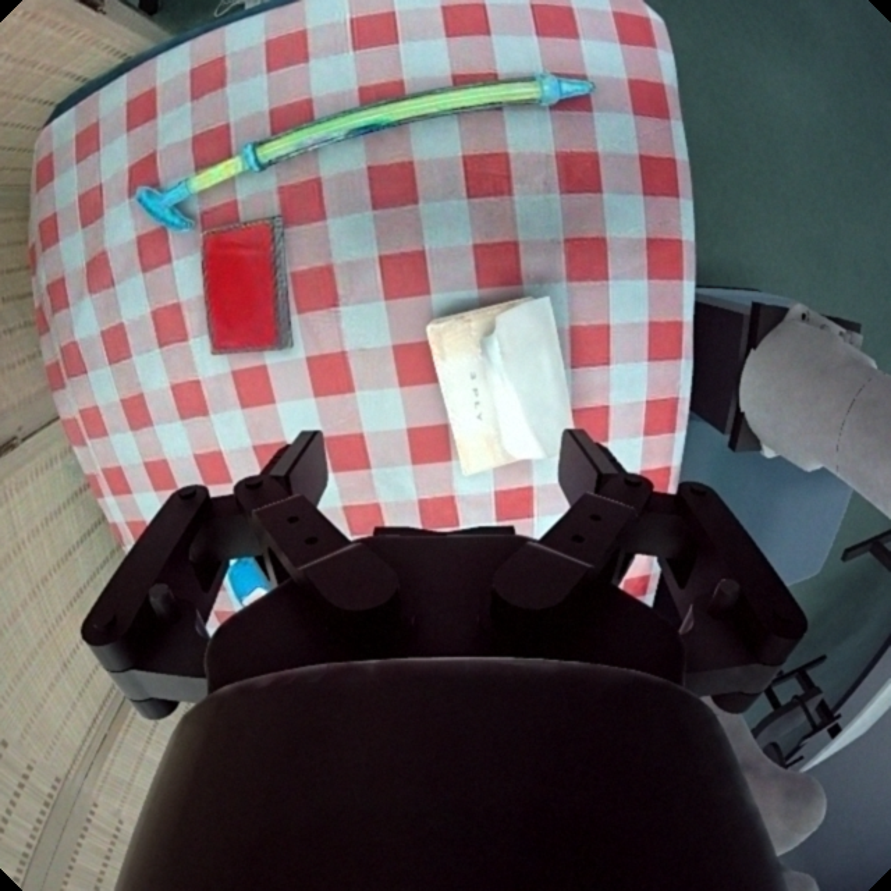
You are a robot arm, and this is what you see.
In gripper coordinates, the vertical delta from the gripper's pointing axis to the surface at (506, 184) is 140 mm up.
Relative to the camera, the tissue packet located at (485, 444) sits at a depth of 363 mm.
The straight-line distance between the gripper tips and the surface at (460, 453) is 212 mm.
